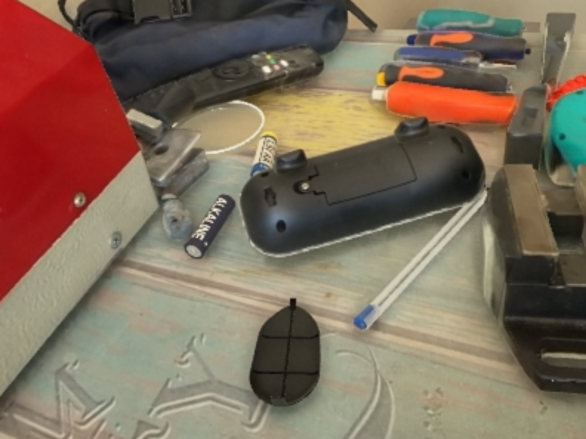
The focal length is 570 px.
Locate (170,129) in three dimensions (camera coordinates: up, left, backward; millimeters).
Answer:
(70, 94, -425)

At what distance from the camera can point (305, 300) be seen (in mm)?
325

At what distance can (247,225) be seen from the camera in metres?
0.336

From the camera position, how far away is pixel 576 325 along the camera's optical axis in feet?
0.918

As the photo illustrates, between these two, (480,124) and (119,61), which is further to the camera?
(119,61)

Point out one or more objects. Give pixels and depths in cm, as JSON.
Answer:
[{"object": "black rounded gadget", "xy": [373, 203], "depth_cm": 33.3}, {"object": "black tv remote", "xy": [289, 65], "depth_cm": 48.4}]

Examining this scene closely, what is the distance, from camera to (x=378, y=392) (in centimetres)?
27.9

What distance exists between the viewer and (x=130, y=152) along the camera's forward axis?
35.4 cm

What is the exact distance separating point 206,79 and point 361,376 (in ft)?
0.972

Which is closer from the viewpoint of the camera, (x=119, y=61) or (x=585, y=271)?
(x=585, y=271)

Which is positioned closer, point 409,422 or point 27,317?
point 409,422

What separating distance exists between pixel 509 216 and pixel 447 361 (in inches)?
3.01

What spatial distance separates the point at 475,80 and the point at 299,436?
11.82 inches

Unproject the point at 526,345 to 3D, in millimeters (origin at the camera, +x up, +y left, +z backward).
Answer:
(-58, -109, -278)

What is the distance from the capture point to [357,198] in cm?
33.2

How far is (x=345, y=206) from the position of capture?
0.331 metres

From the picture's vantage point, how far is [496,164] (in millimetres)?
393
